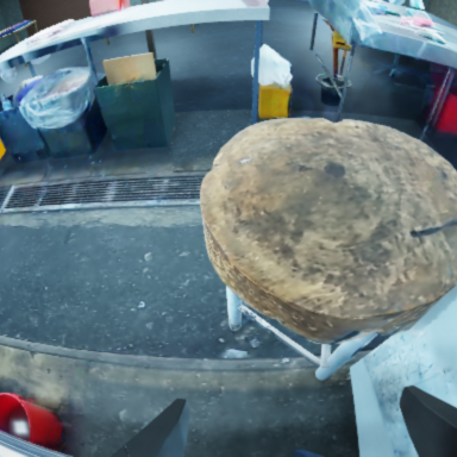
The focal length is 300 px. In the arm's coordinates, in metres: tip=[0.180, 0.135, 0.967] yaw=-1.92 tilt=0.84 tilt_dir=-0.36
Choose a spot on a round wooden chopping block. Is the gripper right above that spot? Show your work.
Round wooden chopping block: pixel (396, 232)
Going straight down, the gripper lands at: (254, 426)
Gap right in the picture ≈ 0.219 m
Gap up in the picture ≈ 0.263 m
Picture right, in the arm's axes = (cos(yaw), sin(yaw)) = (cos(-1.92), sin(-1.92)) = (-0.342, -0.940)
Picture up, in the arm's axes = (-sin(yaw), cos(yaw)) = (0.940, -0.342)
Move = gap right × picture right + gap up × picture up = 0.219 × (-0.342, -0.940) + 0.263 × (0.940, -0.342) = (0.172, -0.296) m
Target = tip + move = (0.180, 0.135) + (0.172, -0.296) = (0.352, -0.161) m
Distance to move = √(0.172² + (-0.296)²) = 0.342 m
Lined up (within 0.02 m)? 0.342 ≥ 0.02, so no
